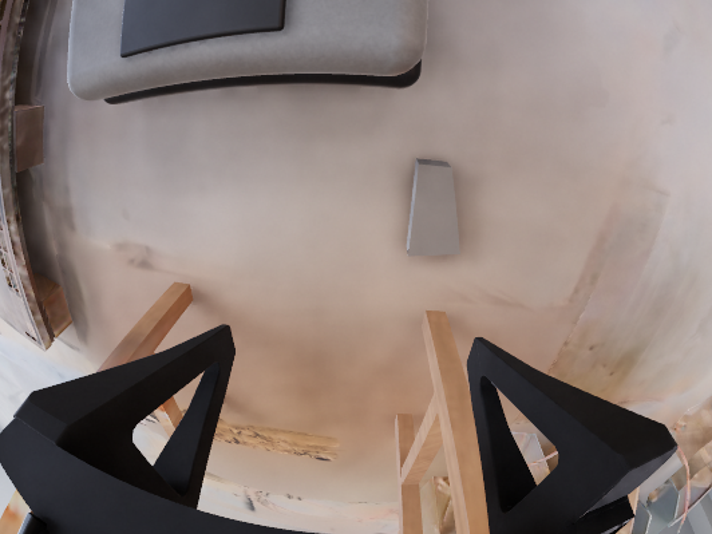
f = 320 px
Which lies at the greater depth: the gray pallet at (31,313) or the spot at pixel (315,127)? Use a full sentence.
From the camera's viewpoint, the farther of the gray pallet at (31,313) and the spot at pixel (315,127) is the gray pallet at (31,313).
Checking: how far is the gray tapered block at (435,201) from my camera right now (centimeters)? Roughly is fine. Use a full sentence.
The gray tapered block at (435,201) is at a depth of 46 cm.
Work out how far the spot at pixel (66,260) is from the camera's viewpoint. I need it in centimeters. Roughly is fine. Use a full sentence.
The z-distance from the camera to the spot at pixel (66,260) is 59 cm.
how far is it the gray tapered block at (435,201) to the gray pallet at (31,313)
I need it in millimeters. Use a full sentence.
The segment joining the gray tapered block at (435,201) and the gray pallet at (31,313) has a length of 1018 mm.
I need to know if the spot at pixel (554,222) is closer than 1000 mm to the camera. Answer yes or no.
yes
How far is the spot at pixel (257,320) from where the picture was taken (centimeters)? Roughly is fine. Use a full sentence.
Measured from the camera, the spot at pixel (257,320) is 63 cm away.
